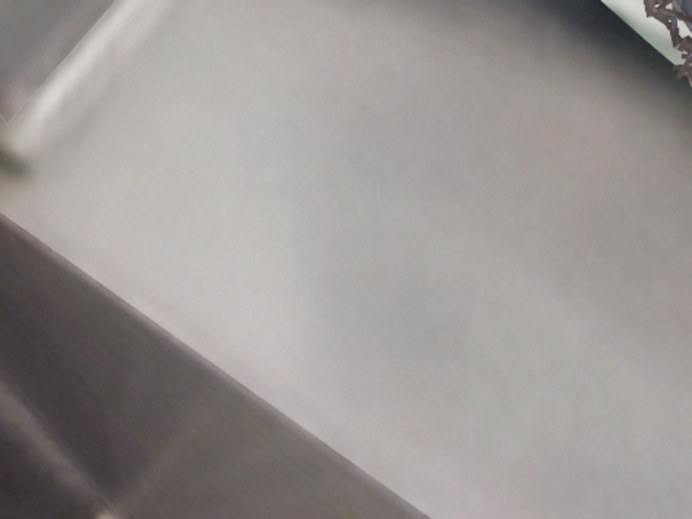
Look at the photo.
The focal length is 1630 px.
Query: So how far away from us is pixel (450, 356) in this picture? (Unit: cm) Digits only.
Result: 18.4
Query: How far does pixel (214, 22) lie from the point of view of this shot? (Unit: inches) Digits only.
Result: 8.1
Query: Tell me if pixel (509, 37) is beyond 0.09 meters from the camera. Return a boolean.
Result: True
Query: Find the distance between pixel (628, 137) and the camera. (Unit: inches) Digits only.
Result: 7.5
